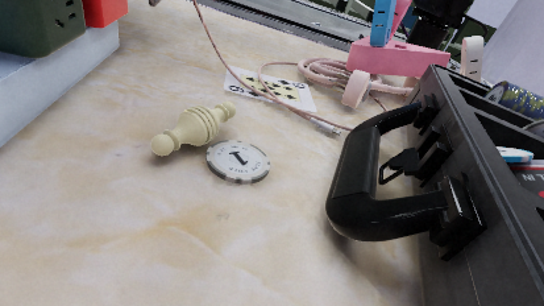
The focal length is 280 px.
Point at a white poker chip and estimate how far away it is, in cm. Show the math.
Location: (233, 153)
Edges: (205, 162), (270, 162)
Apparent span = 270 - 205 = 65 px
True span ≈ 4.0 cm
Depth = focal length · true span / apparent span = 280 · 4.0 / 65 = 17.2 cm
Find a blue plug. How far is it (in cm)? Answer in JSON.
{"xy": [382, 32], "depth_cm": 30.7}
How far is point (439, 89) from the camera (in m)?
0.211
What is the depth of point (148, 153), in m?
0.154
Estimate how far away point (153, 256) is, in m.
0.110
